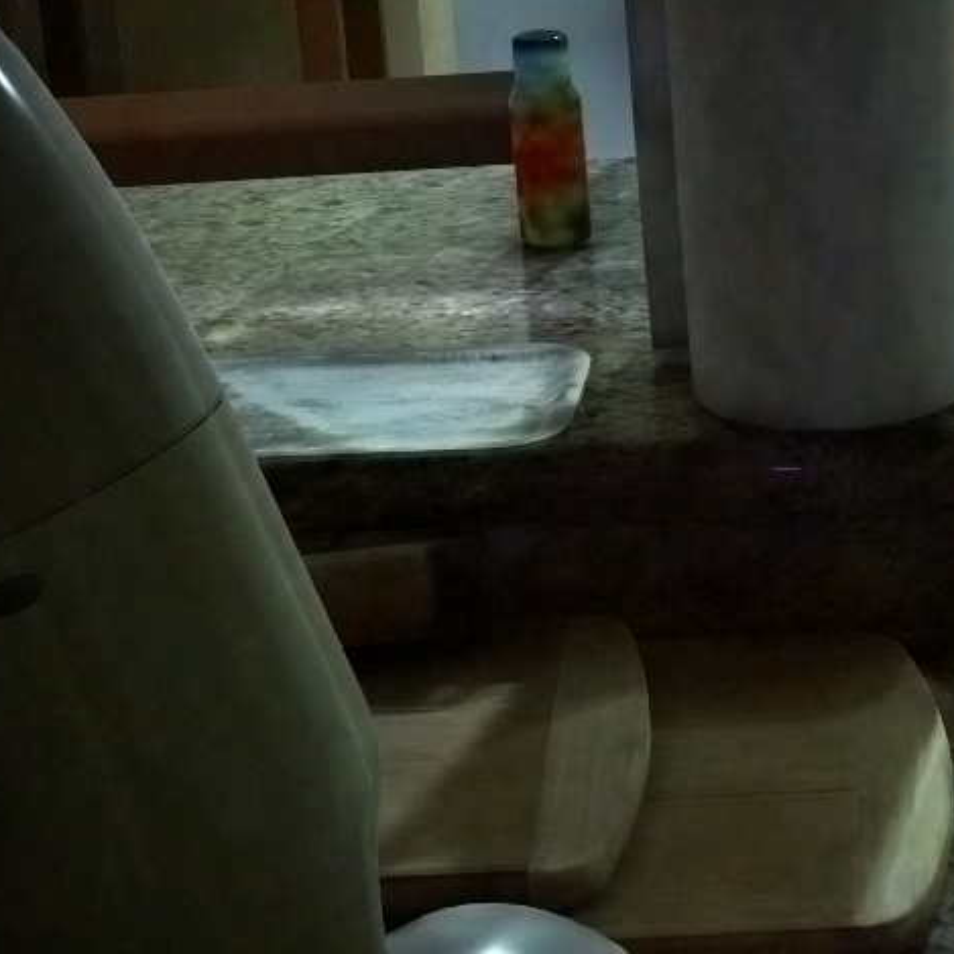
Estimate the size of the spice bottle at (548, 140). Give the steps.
True size ~ 11.3 cm
Opposite edges: (539, 30), (557, 245)
Size in the image = sqrt((557 - 539)**2 + (245 - 30)**2) = 216 px
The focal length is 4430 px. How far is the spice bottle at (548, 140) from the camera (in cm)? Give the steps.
Depth = focal length * true size / size in the image = 4430 * 11.3 / 216 = 231.8 cm
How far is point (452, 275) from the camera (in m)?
2.284
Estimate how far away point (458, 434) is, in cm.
202.9
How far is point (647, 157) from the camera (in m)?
2.094
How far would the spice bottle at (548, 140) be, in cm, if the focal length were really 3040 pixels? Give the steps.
Depth = focal length * true size / size in the image = 3040 * 11.3 / 216 = 159.0 cm
